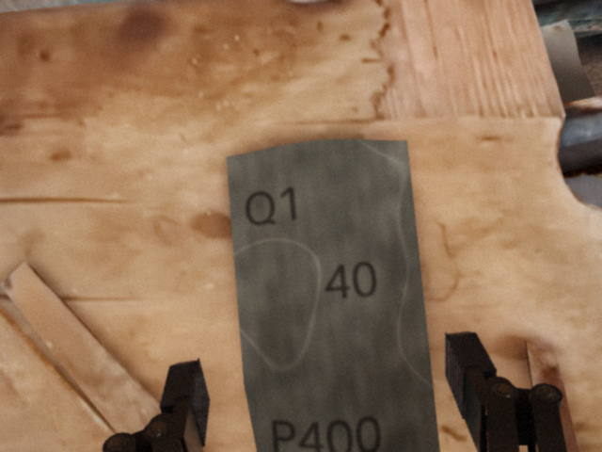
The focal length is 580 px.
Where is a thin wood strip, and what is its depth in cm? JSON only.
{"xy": [43, 300], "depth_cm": 20.7}
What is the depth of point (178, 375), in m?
0.164
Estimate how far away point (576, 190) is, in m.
0.318
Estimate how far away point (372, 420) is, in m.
0.193
